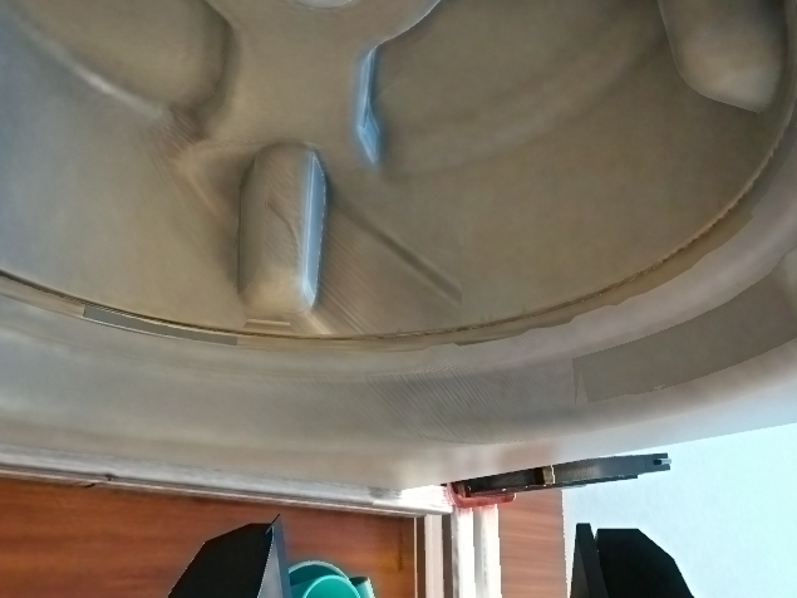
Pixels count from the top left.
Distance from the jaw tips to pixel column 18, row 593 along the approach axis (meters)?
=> approx. 0.124 meters
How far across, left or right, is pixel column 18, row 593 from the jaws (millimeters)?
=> left: 173 millimeters
